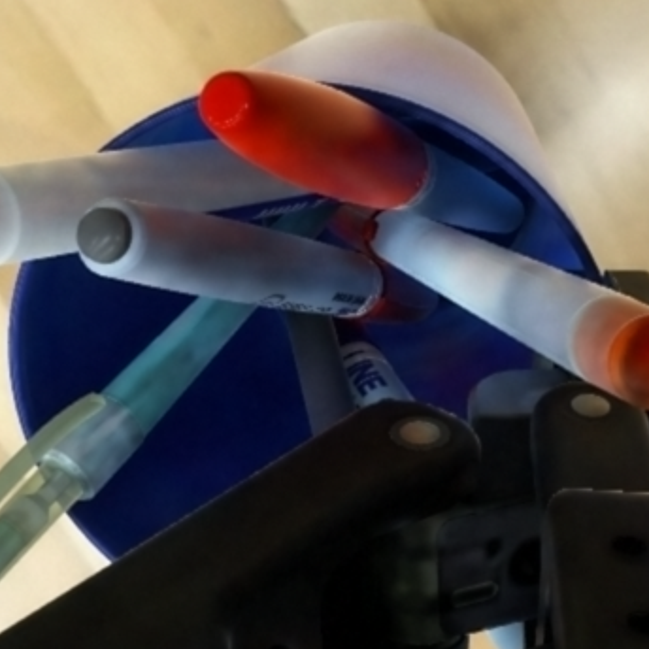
1. How far from the camera would you say the marker @ <293, 263> is? In millimetres, please.
151mm
2. Identify the one closer to the camera: the translucent writing utensil @ <74, 440> or the surface at <312, 517>.
the surface at <312, 517>
3. Could you estimate how far the white pen @ <544, 308> is from the camera? In millimetres, please.
107mm
4. What is the distance between the camera and the surface at <397, 53>? In millimetres, please.
172mm
5. Can you tell how far the surface at <165, 48> is from the camera? In millimetres, please.
269mm
6. What depth does the camera see the surface at <176, 385> at? In millimetres, please.
167mm
7. How far does the camera sit from the surface at <34, 334>? In millimetres, please.
164mm
